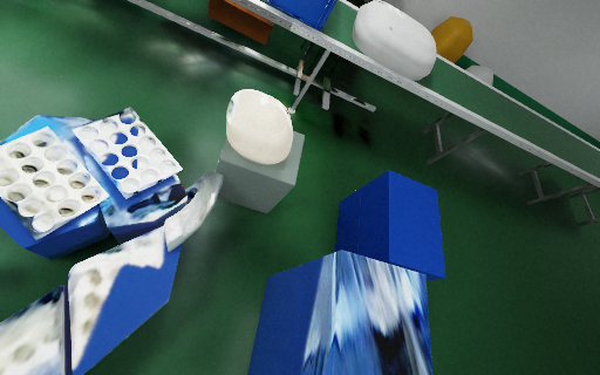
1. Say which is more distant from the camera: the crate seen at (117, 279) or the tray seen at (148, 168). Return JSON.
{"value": "tray"}
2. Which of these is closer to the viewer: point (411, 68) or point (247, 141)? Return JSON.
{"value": "point (247, 141)"}
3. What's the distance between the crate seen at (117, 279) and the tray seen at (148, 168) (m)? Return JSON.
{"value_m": 0.54}
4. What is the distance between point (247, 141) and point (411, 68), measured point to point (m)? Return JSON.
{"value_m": 1.39}
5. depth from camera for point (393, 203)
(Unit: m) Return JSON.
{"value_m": 1.65}
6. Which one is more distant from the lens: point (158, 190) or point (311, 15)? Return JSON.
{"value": "point (311, 15)"}
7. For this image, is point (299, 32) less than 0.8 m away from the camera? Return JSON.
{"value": false}
